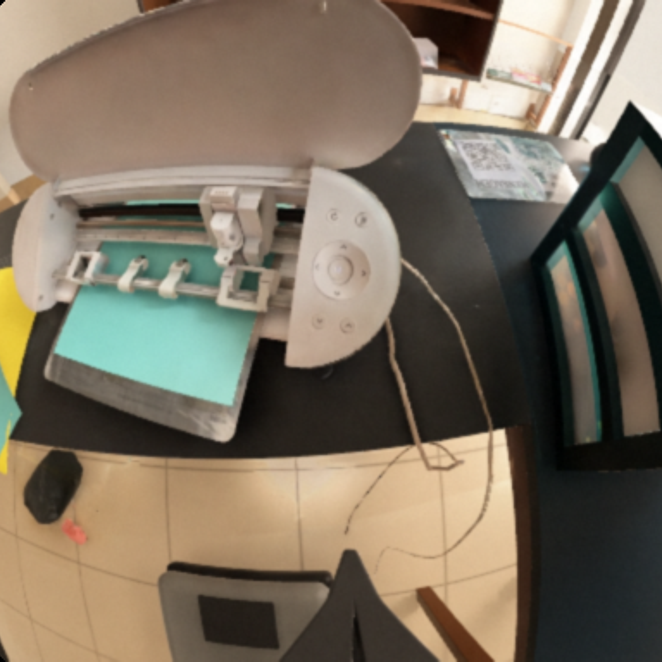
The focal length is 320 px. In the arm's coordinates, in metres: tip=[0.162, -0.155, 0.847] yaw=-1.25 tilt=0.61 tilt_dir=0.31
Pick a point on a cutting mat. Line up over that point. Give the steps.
Cutting mat: at (118, 330)
Where the gripper would land: (337, 473)
Offset right in the picture ≈ -0.205 m
Offset up in the picture ≈ 0.135 m
Picture right, in the arm's axes = (cos(yaw), sin(yaw)) = (cos(-1.25), sin(-1.25)) = (0.315, -0.949)
Picture up, in the arm's axes = (-sin(yaw), cos(yaw)) = (0.949, 0.315)
Move = offset right · picture right + offset up · picture up = -0.205 · (0.315, -0.949) + 0.135 · (0.949, 0.315) = (0.064, 0.237) m
Goal = tip + move = (0.162, -0.155) + (0.064, 0.237) = (0.226, 0.082) m
Length of the move = √(0.064² + 0.237²) = 0.245 m
Lined up before moving (within 0.02 m)? 0.245 ≥ 0.02, so no
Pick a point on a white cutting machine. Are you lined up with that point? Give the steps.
White cutting machine: at (266, 106)
Where the gripper would land: (337, 473)
Offset right in the picture ≈ -0.057 m
Offset up in the picture ≈ 0.257 m
Picture right, in the arm's axes = (cos(yaw), sin(yaw)) = (cos(-1.25), sin(-1.25)) = (0.315, -0.949)
Picture up, in the arm's axes = (-sin(yaw), cos(yaw)) = (0.949, 0.315)
Move = offset right · picture right + offset up · picture up = -0.057 · (0.315, -0.949) + 0.257 · (0.949, 0.315) = (0.226, 0.135) m
Goal = tip + move = (0.162, -0.155) + (0.226, 0.135) = (0.388, -0.020) m
Length of the move = √(0.226² + 0.135²) = 0.263 m
Lined up (within 0.02 m)? 0.263 ≥ 0.02, so no
